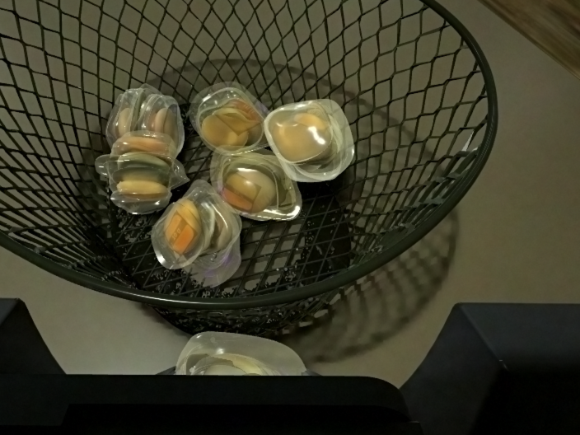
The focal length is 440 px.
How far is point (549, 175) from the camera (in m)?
0.26
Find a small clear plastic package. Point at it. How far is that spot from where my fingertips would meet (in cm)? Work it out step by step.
Where the fingertips would meet: pixel (237, 377), depth ≈ 15.6 cm
Small clear plastic package: pixel (216, 226), depth ≈ 20.1 cm
Forward = object depth - fingertip depth = 20.1 - 15.6 = 4.5 cm
Right of the fingertips ≈ -1.1 cm
Down from the fingertips ≈ -5.3 cm
Straight-line distance = sqrt(forward^2 + right^2 + down^2) = sqrt(4.5^2 + (-1.1)^2 + (-5.3)^2) = 7.0 cm
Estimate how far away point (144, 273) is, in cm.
22.2
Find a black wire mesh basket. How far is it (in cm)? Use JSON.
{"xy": [175, 306], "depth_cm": 10.5}
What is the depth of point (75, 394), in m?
0.04
